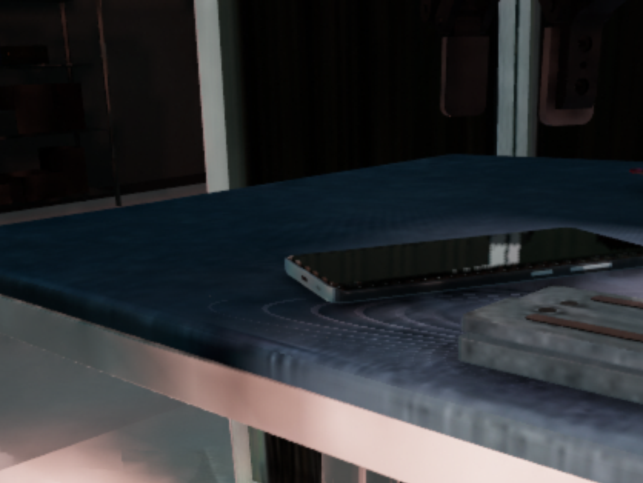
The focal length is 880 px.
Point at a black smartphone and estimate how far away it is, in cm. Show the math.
Location: (519, 249)
Edges: (297, 281), (641, 245)
Apparent size = √((641 - 297)² + (281 - 245)²) = 346 px
Physical size ≈ 16.5 cm
Depth = focal length · physical size / apparent size = 880 · 16.5 / 346 = 42.0 cm
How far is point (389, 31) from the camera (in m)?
1.21
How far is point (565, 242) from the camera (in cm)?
43.0
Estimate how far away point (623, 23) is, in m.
1.01
